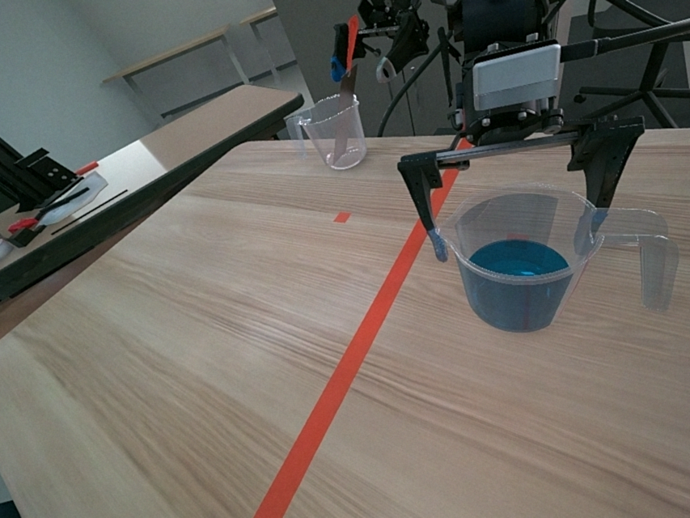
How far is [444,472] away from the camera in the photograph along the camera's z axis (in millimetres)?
192

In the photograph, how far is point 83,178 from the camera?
914 millimetres

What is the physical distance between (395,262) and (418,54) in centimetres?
31.9

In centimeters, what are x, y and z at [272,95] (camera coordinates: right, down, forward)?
(-20.6, -47.5, 90.6)

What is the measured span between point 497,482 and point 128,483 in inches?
11.38

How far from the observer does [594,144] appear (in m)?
0.19

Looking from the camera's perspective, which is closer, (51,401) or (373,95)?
(51,401)

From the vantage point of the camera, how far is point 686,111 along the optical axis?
4.194ft

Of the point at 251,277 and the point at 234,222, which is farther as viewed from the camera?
the point at 234,222

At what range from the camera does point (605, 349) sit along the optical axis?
0.20 meters

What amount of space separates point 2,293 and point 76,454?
603mm

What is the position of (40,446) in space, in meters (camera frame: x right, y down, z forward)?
(-0.299, 0.185, 0.329)

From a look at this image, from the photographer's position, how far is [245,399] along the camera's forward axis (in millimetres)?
281

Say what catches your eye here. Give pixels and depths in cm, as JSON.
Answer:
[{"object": "thin rectangular slab", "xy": [349, 87], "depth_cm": 41.5}, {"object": "blue liquid", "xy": [543, 253], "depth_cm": 23.0}, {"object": "empty clear measuring cup", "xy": [331, 129], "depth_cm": 43.7}]

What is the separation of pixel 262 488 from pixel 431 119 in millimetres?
1165

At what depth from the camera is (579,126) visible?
0.20 m

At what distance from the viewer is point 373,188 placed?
0.43 m

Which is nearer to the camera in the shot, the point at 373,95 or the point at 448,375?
the point at 448,375
